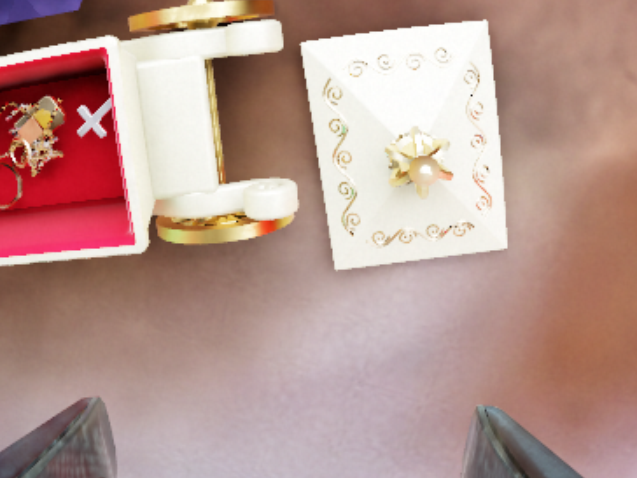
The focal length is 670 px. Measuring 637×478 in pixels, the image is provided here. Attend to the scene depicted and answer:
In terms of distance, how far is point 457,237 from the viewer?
28.0 centimetres

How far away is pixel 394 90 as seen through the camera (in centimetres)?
25.8

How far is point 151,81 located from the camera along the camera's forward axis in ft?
0.73

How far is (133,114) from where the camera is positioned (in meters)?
0.21

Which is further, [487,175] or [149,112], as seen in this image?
[487,175]

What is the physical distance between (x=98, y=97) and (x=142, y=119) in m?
0.02

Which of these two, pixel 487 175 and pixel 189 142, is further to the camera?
pixel 487 175

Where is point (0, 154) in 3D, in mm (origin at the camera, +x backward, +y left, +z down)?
(-232, 120, -33)

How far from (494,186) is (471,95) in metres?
0.04

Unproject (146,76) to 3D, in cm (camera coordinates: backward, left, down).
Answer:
(-22.1, 5.9, -5.7)

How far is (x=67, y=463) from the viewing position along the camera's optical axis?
73mm

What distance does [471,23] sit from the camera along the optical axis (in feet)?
0.84

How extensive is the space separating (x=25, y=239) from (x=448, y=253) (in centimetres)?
17.2

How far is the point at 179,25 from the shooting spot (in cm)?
25.4

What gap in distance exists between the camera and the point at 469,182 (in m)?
0.27

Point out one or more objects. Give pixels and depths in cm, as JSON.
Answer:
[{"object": "gold jewellery", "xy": [32, 126], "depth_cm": 21.8}, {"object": "cream carriage jewellery box", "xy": [132, 165], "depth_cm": 19.6}, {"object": "cream lid", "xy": [417, 98], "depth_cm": 25.6}]

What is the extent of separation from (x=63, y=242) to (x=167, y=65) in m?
0.07
